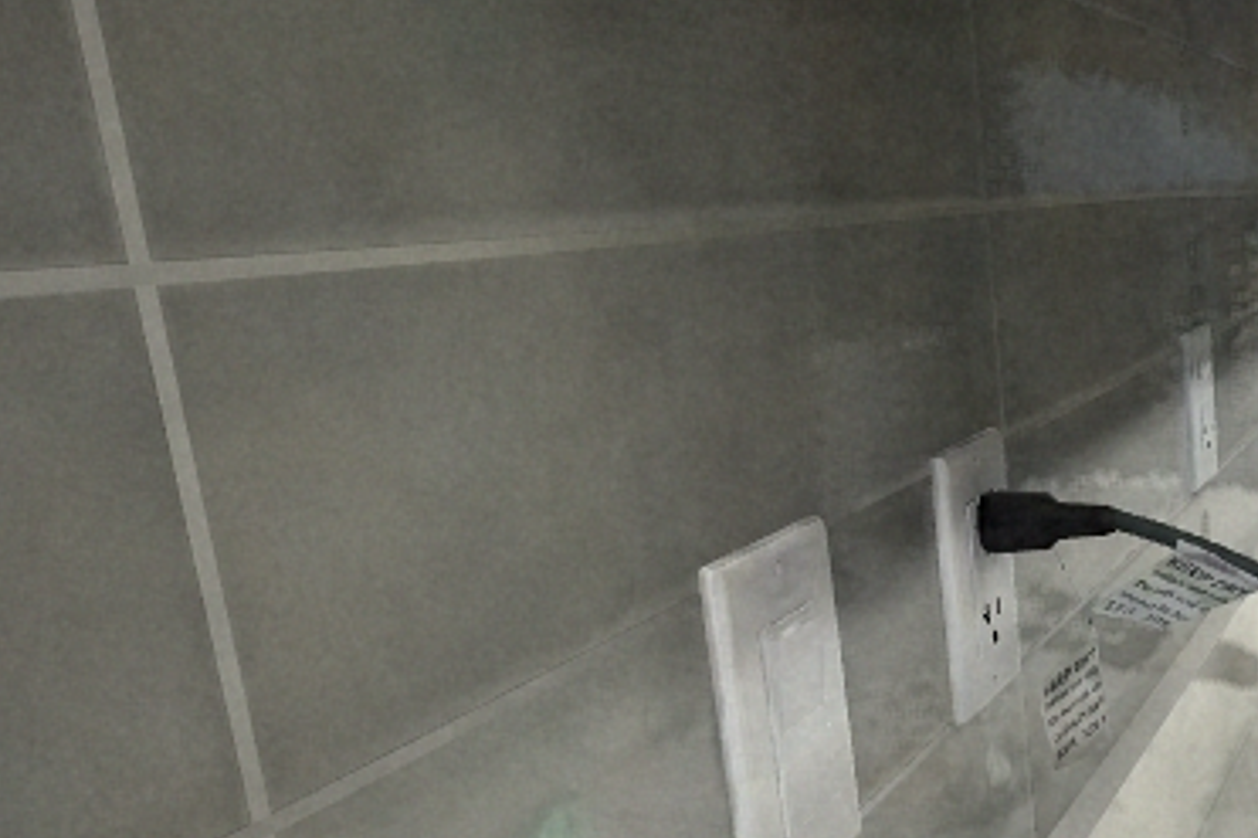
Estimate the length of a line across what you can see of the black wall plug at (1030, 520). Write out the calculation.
True size ≈ 5.5 cm
Edge pixels: (977, 520), (1114, 520)
Size in the image = 1114 - 977 = 137 px
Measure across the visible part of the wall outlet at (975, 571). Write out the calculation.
True size ≈ 11.2 cm
Edge pixels: (965, 441), (986, 701)
Size in the image = sqrt((986 - 965)^2 + (701 - 441)^2) = 261 px
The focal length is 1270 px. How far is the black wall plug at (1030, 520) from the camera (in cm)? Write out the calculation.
Depth = focal length * true size / size in the image = 1270 * 5.5 / 137 = 51.0 cm
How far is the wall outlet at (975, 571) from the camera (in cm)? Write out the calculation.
Depth = focal length * true size / size in the image = 1270 * 11.2 / 261 = 54.5 cm
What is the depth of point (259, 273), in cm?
23.8
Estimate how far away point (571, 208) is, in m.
0.316
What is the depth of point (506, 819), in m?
0.297
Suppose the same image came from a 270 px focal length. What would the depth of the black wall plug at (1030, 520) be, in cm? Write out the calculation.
Depth = focal length * true size / size in the image = 270 * 5.5 / 137 = 10.8 cm
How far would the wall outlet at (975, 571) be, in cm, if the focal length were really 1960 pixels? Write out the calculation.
Depth = focal length * true size / size in the image = 1960 * 11.2 / 261 = 84.1 cm
